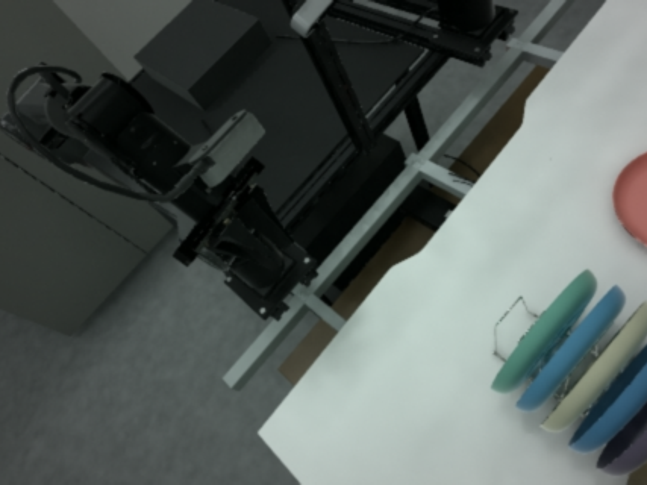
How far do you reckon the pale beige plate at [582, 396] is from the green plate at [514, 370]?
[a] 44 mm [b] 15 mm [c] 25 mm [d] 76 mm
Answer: d
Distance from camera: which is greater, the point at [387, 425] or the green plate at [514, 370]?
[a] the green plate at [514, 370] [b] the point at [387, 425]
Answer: b
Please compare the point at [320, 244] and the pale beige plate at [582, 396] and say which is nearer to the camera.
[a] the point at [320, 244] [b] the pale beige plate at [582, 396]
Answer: b
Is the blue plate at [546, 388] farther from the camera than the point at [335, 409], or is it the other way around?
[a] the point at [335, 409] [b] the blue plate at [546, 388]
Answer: a
